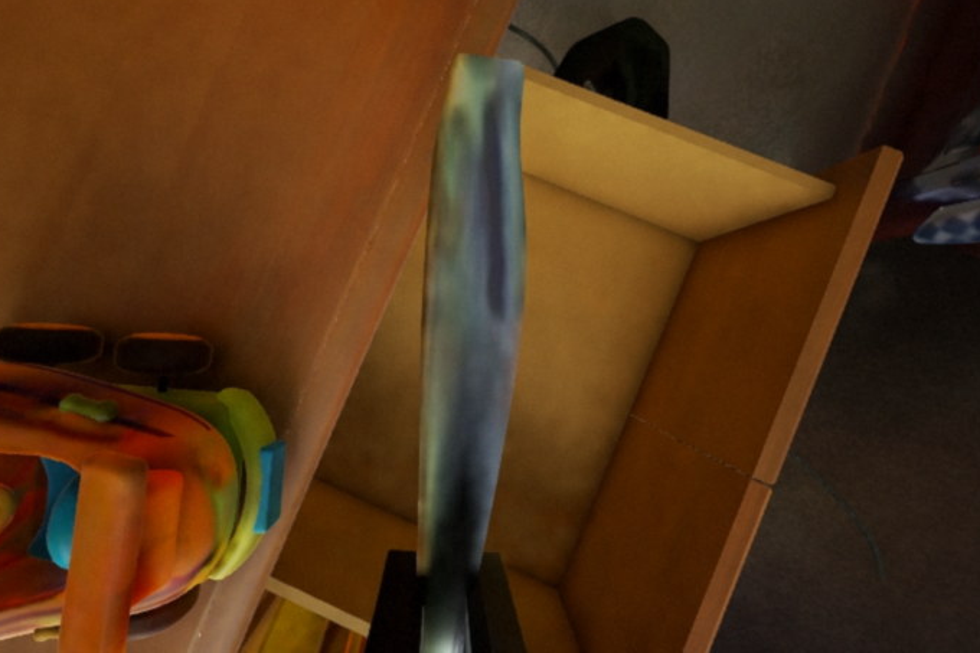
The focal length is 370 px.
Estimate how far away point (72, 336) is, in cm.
13.0
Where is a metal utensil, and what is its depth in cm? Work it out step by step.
Position in the image: (473, 296)
Endpoints: (421, 352), (518, 356)
Size in the image = sqrt((518 - 421)**2 + (356 - 352)**2) = 97 px
Actual size ~ 1.7 cm
Distance from the camera = focal length * actual size / size in the image = 370 * 1.7 / 97 = 6.5 cm
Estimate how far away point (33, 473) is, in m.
0.12
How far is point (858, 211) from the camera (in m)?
0.18
